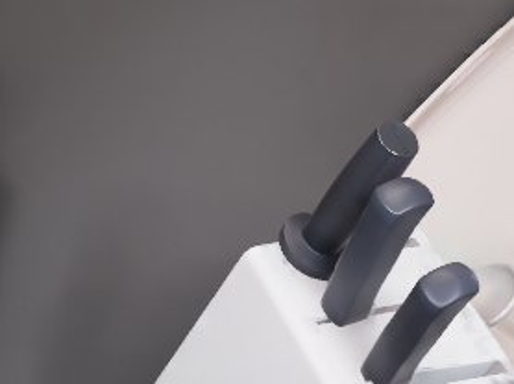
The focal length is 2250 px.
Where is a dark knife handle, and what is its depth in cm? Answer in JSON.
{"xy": [389, 218], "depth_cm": 64.1}
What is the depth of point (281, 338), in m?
0.680
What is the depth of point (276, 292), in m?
0.681
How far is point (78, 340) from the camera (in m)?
0.831
